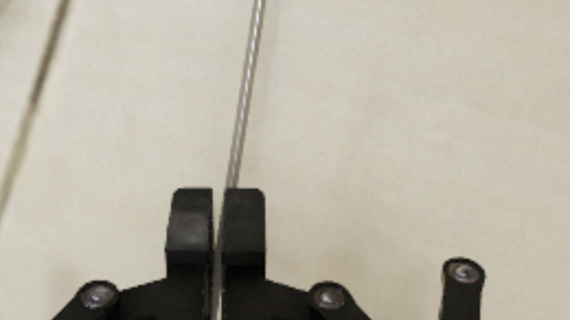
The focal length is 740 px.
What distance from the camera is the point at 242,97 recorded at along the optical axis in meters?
0.150

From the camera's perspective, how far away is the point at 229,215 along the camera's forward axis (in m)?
0.140

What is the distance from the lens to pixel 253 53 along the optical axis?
149mm

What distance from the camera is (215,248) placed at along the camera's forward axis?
0.153 m
